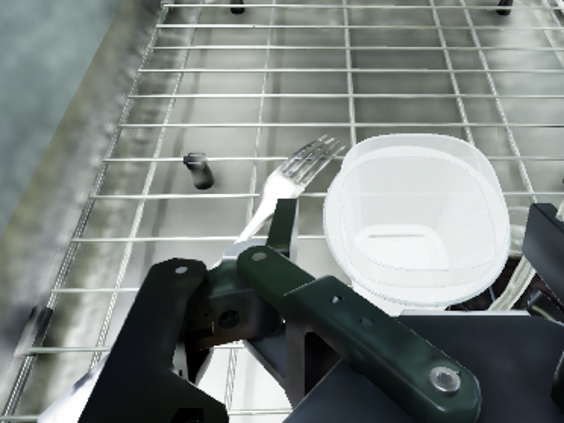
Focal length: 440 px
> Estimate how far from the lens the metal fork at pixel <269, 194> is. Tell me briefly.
Looks like 0.235 metres.
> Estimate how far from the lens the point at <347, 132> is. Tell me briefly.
Looks like 0.302 metres.
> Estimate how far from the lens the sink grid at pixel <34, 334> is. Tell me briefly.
Looks like 0.217 metres.
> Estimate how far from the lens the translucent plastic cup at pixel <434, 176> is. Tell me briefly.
Looks like 0.196 metres.
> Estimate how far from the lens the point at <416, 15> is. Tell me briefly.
Looks like 0.364 metres.
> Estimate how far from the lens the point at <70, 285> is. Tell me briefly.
Looks like 0.245 metres.
